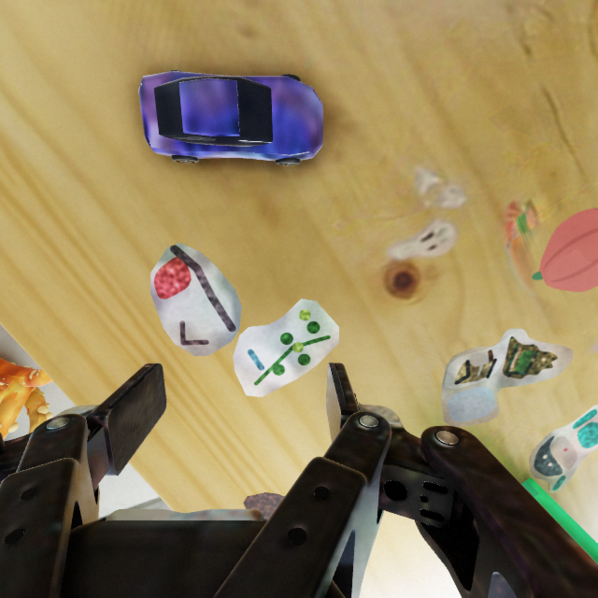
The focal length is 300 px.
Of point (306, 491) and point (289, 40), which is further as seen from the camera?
point (289, 40)

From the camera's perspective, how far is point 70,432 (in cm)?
7.7

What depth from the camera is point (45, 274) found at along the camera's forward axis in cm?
15.2

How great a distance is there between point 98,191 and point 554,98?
21.8 centimetres

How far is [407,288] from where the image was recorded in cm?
16.0

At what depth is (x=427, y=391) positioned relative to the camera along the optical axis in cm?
17.5

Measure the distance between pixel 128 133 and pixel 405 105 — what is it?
5.01 inches

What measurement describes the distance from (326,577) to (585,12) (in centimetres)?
22.4

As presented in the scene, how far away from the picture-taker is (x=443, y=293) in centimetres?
16.1

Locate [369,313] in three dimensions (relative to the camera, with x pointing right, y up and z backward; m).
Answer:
(0.038, -0.008, -0.163)

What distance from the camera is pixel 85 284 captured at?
0.154 m

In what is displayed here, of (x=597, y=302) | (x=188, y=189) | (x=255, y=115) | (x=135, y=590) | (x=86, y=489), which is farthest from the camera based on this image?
(x=597, y=302)

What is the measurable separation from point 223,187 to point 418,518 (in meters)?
0.144

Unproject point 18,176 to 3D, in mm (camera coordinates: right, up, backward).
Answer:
(-131, 57, -141)

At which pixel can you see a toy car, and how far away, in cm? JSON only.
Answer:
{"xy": [190, 100], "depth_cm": 11.9}

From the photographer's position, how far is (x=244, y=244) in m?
0.152

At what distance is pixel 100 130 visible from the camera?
0.452 feet
